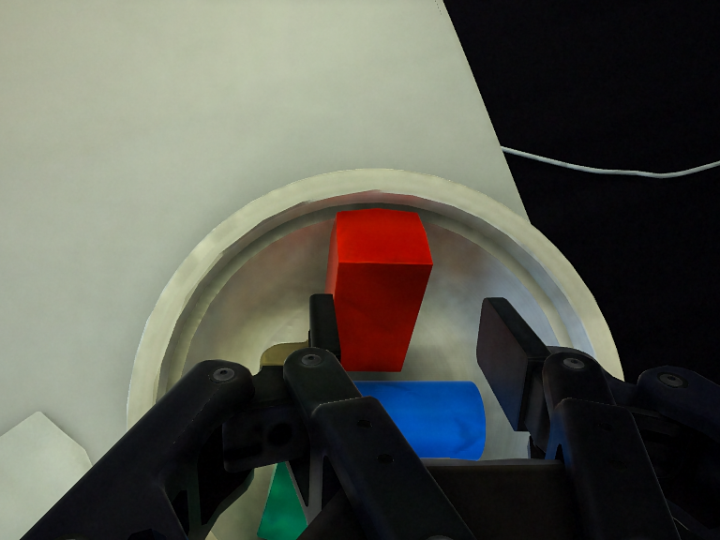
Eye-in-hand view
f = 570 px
31 centimeters — is the red block near (373, 261) closer than that to the camera?
A: No
B: Yes
Answer: B
Let me check the distance from the red block near (373, 261) to the surface at (689, 235).
A: 76 centimeters
B: 35 centimeters
C: 52 centimeters
D: 112 centimeters
Answer: D
If I'm looking through this camera, how far away is the surface at (685, 523)?
A: 6 centimeters
B: 1 centimeter
C: 3 centimeters
D: 12 centimeters
Answer: D
